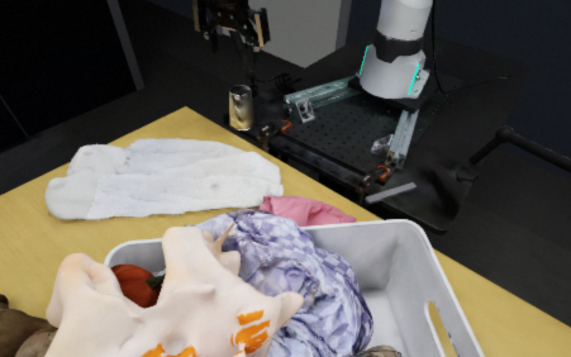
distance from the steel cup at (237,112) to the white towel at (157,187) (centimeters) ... 25.8
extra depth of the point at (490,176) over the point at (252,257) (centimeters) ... 145.5
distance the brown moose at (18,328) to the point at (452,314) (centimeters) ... 52.8
